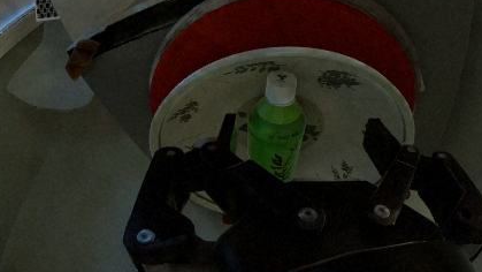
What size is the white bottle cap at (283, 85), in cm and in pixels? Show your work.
Actual size ≈ 2.9 cm
Edge pixels: (266, 85), (296, 85)
Size in the image = 296 - 266 = 30 px
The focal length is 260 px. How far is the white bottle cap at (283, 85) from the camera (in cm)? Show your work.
Distance from the camera = focal length × actual size / size in the image = 260 × 2.9 / 30 = 25.1 cm
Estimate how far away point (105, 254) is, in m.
0.55
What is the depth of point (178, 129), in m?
0.31
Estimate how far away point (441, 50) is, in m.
0.26
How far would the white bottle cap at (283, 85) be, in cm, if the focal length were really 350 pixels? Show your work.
Distance from the camera = focal length × actual size / size in the image = 350 × 2.9 / 30 = 33.8 cm
